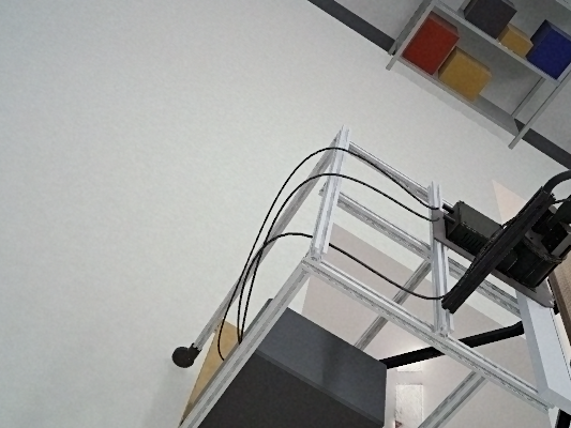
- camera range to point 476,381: 42.1 inches.
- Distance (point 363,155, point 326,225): 15.6 inches.
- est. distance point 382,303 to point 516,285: 13.8 inches.
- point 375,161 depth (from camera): 57.4 inches.
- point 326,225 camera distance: 43.1 inches.
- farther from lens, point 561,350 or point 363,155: Point 363,155.
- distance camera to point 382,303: 40.8 inches.
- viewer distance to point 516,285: 50.1 inches.
